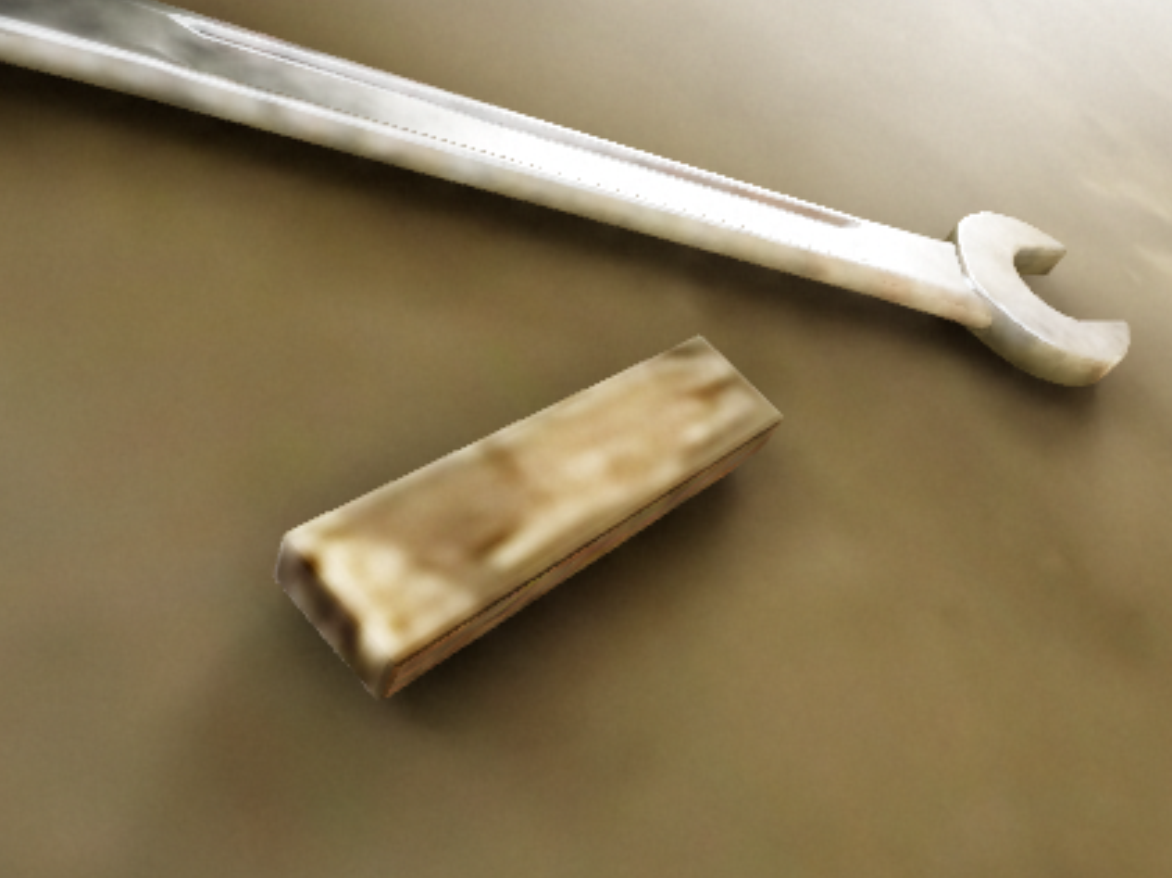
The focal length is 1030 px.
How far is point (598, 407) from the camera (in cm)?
11.0
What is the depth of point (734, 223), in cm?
14.7
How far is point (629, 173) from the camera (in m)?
0.145
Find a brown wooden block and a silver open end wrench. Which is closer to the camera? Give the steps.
Brown wooden block: at (406, 557), depth ≈ 8.8 cm
Silver open end wrench: at (140, 40), depth ≈ 11.6 cm
Depths: 8.8 < 11.6
Answer: brown wooden block
